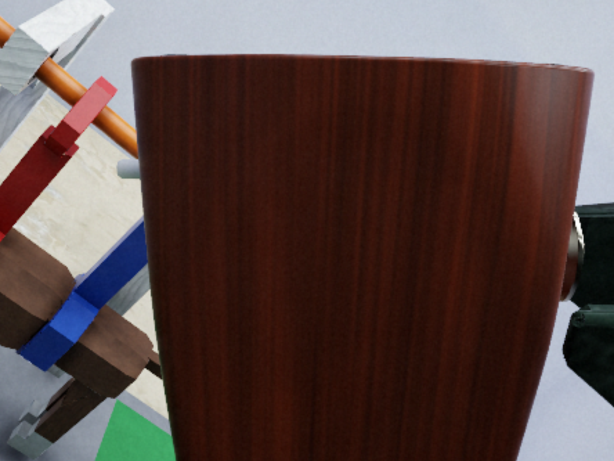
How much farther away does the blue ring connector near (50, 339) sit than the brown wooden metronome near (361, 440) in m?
0.179 meters.
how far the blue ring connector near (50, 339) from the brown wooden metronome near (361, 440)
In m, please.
0.220 meters.
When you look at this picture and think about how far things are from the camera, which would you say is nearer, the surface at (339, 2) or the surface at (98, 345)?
The surface at (98, 345).
